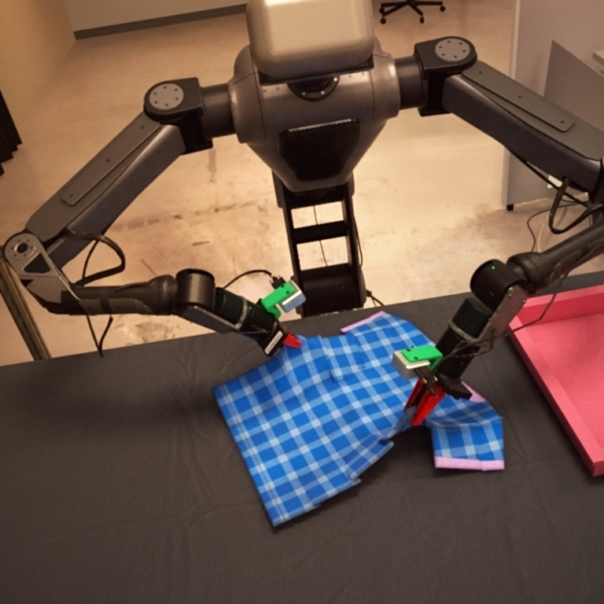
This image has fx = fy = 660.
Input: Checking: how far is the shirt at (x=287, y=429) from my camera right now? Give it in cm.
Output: ~113.7 cm
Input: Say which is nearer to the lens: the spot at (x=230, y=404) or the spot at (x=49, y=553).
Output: the spot at (x=49, y=553)
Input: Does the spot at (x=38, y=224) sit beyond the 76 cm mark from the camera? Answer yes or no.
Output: yes
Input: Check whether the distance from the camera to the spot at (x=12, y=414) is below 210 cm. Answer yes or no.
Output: yes
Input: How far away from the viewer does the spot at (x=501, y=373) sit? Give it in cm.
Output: ~118.7 cm
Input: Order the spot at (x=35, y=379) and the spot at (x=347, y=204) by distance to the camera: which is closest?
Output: the spot at (x=35, y=379)
